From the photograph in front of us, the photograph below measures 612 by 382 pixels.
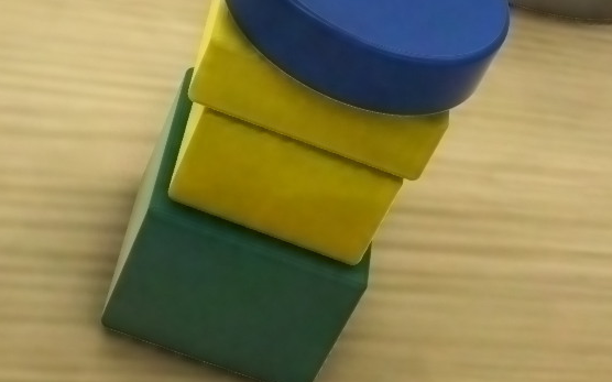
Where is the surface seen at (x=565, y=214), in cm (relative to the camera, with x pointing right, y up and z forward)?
(4.7, -0.4, 29.1)

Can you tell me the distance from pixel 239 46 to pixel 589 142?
0.128m

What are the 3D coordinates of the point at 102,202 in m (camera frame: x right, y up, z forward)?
(-0.031, -0.002, 0.249)

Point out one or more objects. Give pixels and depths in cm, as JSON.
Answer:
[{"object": "green block", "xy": [155, 288], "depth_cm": 22.3}]

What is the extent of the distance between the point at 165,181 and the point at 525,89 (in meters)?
0.116

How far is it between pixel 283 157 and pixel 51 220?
0.161 ft

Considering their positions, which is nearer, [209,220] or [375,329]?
[209,220]

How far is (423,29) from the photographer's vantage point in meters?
0.198

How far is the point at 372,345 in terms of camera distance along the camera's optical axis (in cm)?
24.8

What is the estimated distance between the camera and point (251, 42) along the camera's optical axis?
0.199m

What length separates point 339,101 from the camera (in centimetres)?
19.7

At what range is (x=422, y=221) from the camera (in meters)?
0.274

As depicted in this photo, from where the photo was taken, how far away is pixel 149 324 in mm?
228

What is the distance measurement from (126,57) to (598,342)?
93mm

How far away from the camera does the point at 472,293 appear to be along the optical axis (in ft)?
0.872

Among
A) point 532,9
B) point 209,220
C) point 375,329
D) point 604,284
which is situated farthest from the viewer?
point 532,9

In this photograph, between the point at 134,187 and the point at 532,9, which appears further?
the point at 532,9

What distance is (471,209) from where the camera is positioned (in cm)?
28.2
